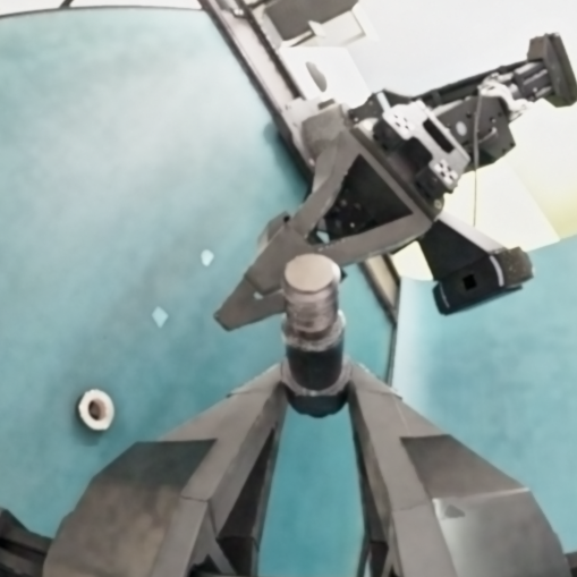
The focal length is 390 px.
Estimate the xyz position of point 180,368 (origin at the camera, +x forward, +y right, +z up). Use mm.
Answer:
(314, -90, -65)

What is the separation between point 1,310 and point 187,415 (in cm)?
16.6

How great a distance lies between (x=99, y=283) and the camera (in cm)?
27.3

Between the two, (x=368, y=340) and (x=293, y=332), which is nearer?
(x=293, y=332)

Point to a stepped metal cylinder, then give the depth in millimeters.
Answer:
(305, 362), 91 millimeters

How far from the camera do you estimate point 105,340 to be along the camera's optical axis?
26.3cm

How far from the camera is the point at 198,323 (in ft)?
1.146

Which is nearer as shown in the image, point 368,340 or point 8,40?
point 8,40

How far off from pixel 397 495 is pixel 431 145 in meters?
0.154

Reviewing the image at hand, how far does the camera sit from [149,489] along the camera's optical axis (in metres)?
0.061

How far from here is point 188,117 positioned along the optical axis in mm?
429

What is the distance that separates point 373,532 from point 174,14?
0.622m

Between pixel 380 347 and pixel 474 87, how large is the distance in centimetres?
47.8

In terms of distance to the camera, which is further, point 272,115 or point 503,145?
point 272,115

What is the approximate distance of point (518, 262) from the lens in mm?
220

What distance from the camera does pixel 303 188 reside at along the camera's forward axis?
25.08 inches

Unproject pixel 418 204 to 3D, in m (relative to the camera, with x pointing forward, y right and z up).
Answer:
(0.172, 0.059, 0.039)

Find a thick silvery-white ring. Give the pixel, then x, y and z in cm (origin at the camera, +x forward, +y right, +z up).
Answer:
(91, 396), at (22.8, -12.9, -6.6)

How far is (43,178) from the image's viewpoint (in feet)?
0.826
